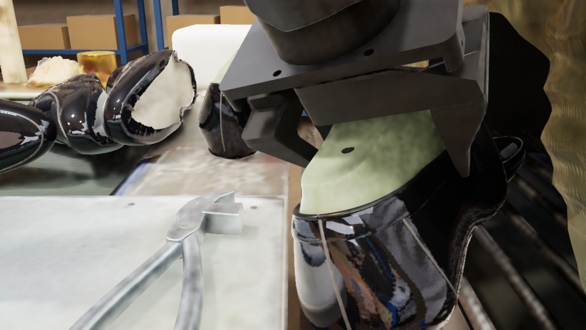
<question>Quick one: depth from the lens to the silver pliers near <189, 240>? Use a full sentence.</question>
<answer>Seen from the camera, the silver pliers near <189, 240> lie at a depth of 0.237 m.</answer>
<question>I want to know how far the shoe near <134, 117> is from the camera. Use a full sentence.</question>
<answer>Seen from the camera, the shoe near <134, 117> lies at a depth of 0.439 m.</answer>
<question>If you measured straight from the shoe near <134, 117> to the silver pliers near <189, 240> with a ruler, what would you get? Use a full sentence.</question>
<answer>Going straight from the shoe near <134, 117> to the silver pliers near <189, 240> covers 0.239 m.</answer>
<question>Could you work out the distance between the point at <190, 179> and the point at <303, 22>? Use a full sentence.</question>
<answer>As the crow flies, the point at <190, 179> to the point at <303, 22> is 0.264 m.</answer>
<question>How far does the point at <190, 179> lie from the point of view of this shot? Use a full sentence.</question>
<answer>From the lens, the point at <190, 179> is about 0.401 m away.</answer>
